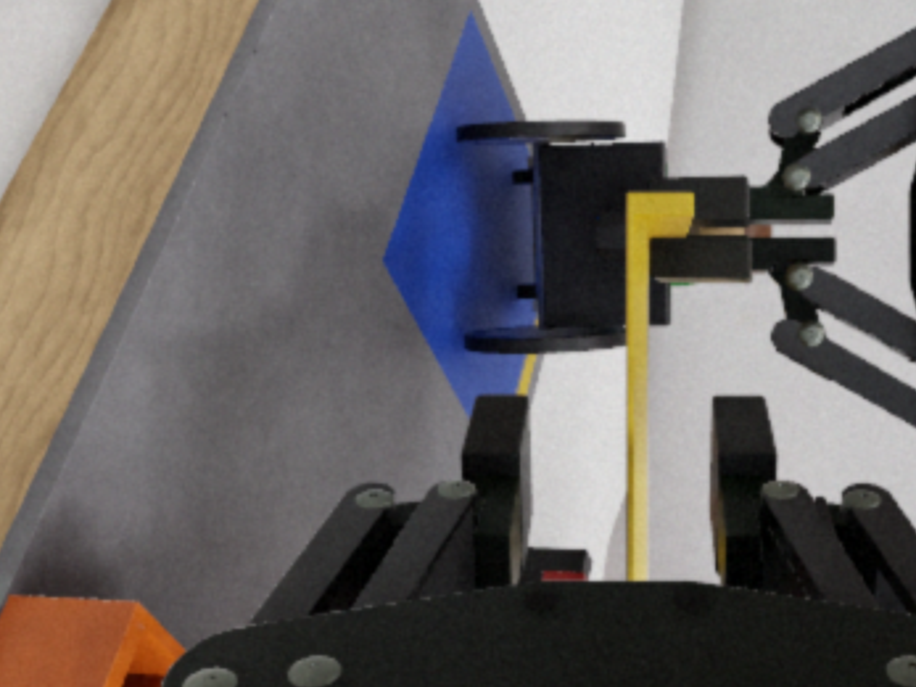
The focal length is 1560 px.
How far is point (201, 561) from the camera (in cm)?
30.5
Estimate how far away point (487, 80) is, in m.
0.447
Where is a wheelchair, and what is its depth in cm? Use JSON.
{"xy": [582, 178], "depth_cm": 41.0}
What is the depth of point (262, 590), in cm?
32.7
